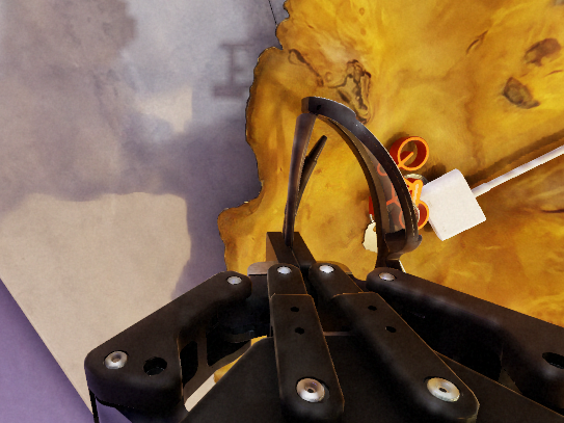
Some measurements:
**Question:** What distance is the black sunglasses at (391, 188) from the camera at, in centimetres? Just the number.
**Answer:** 16.3

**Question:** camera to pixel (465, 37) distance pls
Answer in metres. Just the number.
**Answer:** 0.207

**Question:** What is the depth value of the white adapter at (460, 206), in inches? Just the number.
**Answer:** 9.5

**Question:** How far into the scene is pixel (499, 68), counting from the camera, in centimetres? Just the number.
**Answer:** 21.6

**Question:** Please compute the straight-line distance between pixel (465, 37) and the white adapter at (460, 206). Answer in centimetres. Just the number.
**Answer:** 9.3

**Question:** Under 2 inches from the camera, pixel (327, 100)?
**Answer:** Nope.

